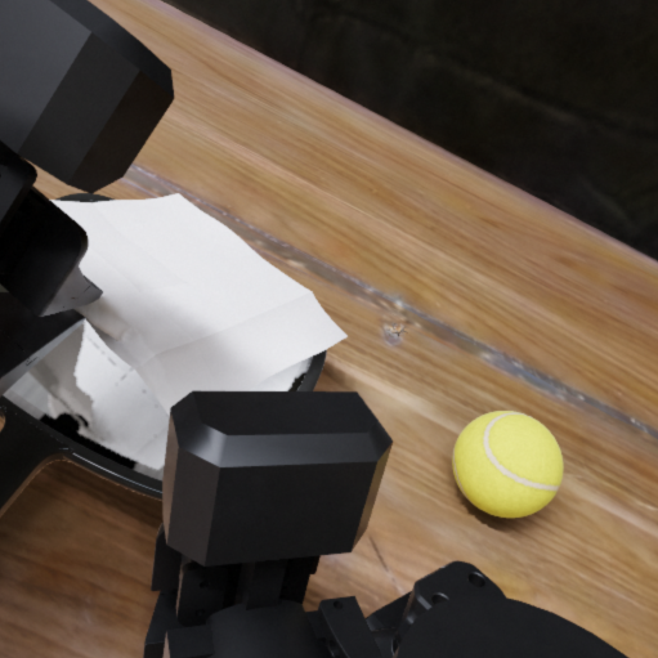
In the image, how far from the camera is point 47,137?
0.473ft

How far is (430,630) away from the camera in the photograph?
0.10 metres

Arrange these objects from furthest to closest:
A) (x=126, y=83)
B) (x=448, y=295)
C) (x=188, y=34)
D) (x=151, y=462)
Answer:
(x=188, y=34), (x=448, y=295), (x=151, y=462), (x=126, y=83)

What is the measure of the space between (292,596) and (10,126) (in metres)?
0.16

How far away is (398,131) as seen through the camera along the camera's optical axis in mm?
651

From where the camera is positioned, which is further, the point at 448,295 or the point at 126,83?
the point at 448,295

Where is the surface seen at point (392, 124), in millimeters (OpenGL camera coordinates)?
(67, 218, -657)

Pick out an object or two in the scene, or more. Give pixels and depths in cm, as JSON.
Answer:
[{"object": "yellow ball", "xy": [501, 466], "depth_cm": 34.6}]

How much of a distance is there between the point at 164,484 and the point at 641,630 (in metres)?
0.34

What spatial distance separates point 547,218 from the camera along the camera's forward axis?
2.113ft

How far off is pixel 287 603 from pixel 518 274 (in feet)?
1.44

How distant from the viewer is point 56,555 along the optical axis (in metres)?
0.28

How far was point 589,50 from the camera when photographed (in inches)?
22.74

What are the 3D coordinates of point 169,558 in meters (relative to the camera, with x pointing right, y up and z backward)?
(-0.053, -0.076, -0.196)

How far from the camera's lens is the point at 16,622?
26.3 centimetres

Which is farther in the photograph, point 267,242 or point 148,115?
point 267,242

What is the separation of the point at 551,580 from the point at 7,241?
35.4 centimetres

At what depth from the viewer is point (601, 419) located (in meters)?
0.48
